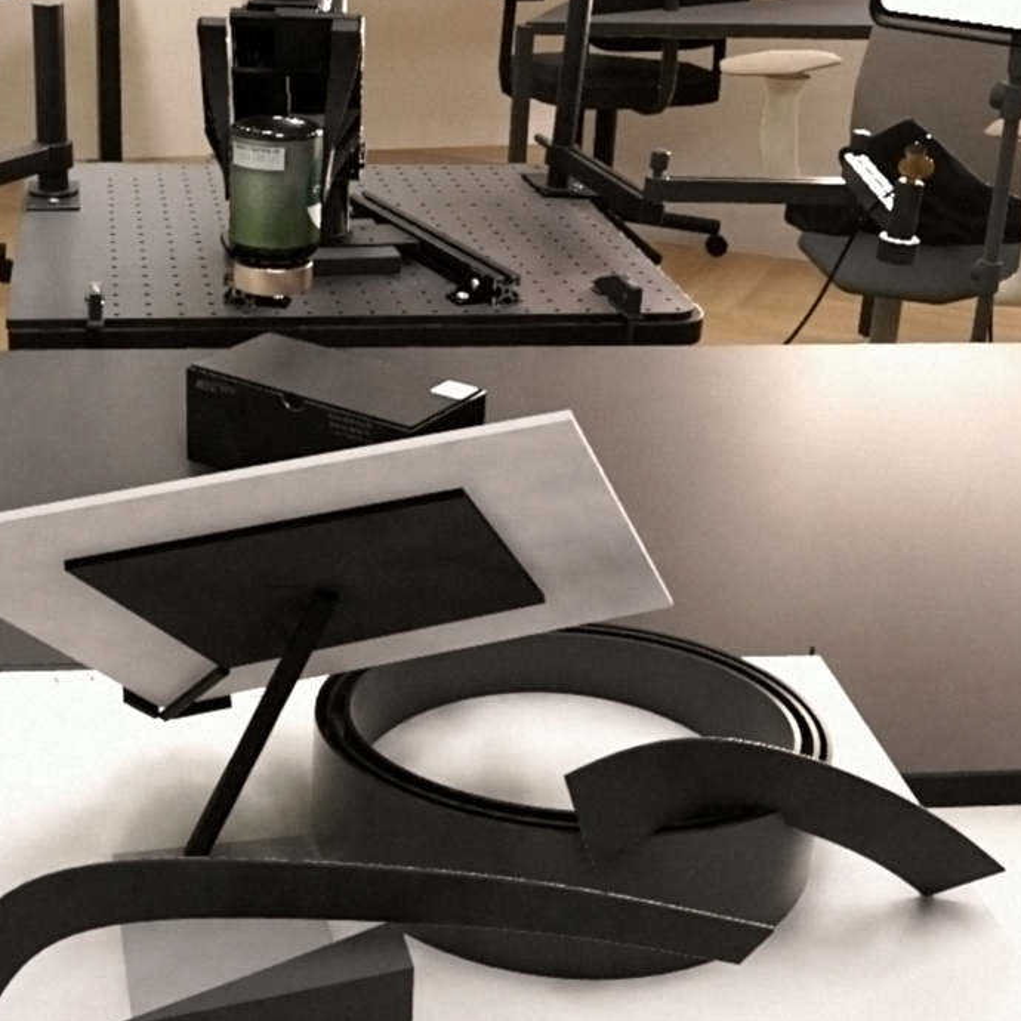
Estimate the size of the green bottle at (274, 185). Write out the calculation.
Actual span ≈ 10.8 cm
Endpoints: (273, 270), (276, 115)
Span in the image = √((276 − 273)² + (270 − 115)²) = 155 px
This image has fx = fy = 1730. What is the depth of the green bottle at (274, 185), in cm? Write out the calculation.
Depth = focal length × actual span ÷ span in the image = 1730 × 10.8 ÷ 155 = 120.5 cm
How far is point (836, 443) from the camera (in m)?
1.379
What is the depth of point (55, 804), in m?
0.747
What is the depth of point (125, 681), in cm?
73.8
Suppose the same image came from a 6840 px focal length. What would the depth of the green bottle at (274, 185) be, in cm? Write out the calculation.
Depth = focal length × actual span ÷ span in the image = 6840 × 10.8 ÷ 155 = 476.6 cm
